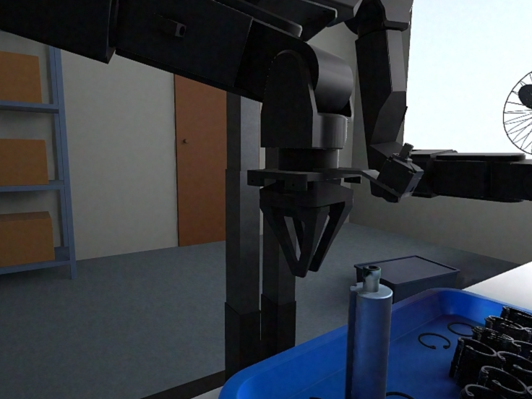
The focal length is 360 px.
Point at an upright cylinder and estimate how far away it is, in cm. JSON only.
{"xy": [361, 326], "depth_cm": 25.6}
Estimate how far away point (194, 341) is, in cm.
179.9
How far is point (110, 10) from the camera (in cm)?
27.3
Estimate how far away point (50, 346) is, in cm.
172.0
